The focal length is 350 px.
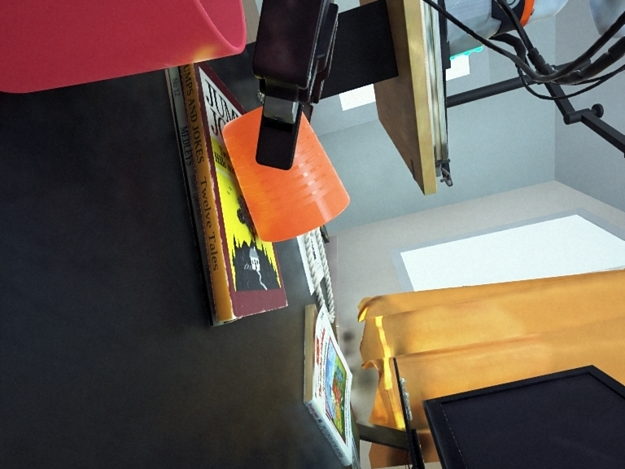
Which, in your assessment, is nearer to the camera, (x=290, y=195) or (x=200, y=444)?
(x=200, y=444)

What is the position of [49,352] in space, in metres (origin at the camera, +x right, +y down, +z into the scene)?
(-0.089, 0.040, 0.119)

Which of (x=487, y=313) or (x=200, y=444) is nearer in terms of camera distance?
(x=200, y=444)

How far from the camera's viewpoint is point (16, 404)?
10.5 centimetres

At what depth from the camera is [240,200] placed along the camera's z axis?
254 millimetres

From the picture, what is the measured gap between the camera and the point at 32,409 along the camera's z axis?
0.359 feet

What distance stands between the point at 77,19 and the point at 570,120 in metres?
1.272

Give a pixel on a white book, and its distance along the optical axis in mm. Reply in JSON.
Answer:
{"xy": [334, 374], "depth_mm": 503}

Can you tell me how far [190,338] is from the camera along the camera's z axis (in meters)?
0.202

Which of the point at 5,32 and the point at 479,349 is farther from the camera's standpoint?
the point at 479,349

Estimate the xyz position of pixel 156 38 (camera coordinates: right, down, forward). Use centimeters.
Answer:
(-4.3, -5.3, 9.6)

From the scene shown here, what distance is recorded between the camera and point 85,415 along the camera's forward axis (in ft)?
0.415

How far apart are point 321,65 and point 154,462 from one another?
0.694ft

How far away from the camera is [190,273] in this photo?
0.712ft

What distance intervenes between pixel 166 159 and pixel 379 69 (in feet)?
2.168

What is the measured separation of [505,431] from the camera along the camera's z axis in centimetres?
107.6

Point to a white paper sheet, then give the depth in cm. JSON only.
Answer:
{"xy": [307, 265], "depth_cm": 56.0}

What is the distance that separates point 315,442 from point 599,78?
680 mm

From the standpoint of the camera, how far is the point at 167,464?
0.527 feet
